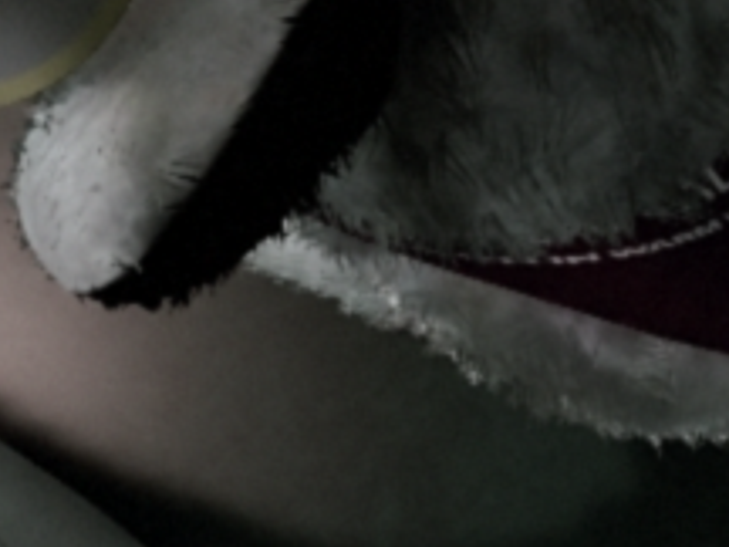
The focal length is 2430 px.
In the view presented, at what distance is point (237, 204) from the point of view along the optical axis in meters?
0.137

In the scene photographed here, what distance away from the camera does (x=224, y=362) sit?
0.950 ft

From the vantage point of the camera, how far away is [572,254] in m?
0.209

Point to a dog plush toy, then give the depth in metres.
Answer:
[639,48], 0.150 metres

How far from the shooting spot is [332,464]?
295 mm

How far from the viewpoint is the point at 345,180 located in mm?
159

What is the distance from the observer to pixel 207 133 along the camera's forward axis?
134 millimetres

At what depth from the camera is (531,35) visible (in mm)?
147
